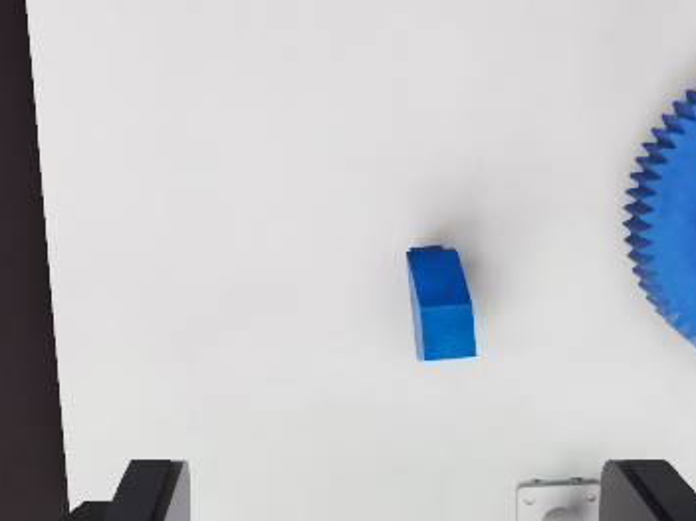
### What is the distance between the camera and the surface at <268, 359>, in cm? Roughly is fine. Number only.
19

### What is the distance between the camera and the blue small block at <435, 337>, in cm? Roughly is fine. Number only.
16

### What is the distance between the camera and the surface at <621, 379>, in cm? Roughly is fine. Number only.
19

